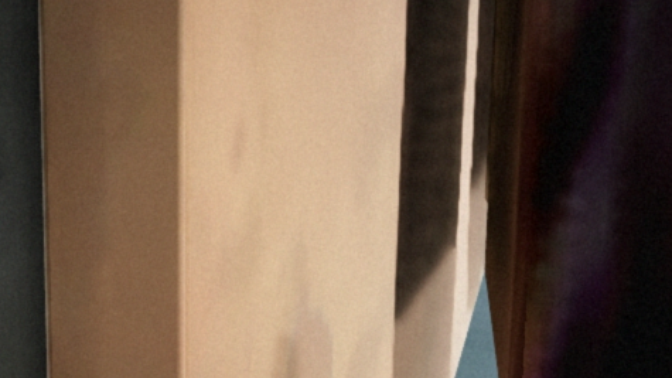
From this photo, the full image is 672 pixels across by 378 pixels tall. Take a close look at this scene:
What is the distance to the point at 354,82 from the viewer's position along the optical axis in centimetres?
10.7

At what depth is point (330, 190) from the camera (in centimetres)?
9.8

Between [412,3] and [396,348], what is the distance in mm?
37

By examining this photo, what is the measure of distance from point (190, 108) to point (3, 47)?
2.1cm

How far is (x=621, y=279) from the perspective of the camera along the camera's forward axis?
0.138 m

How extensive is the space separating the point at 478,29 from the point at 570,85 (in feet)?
0.395

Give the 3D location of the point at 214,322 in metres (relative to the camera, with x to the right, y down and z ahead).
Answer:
(-0.006, 0.007, 0.066)

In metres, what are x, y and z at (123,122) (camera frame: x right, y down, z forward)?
(-0.009, -0.003, 0.060)

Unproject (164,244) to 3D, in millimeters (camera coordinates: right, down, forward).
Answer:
(-8, 2, 60)

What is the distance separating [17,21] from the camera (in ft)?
0.247

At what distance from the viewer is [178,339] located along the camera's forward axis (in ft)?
0.200

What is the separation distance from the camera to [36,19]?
0.075 m

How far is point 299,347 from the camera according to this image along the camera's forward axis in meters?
0.089

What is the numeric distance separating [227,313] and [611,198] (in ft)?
0.248

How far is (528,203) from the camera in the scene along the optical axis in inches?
5.41

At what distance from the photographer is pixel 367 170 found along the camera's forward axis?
0.117 metres

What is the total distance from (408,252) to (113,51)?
9.7 centimetres
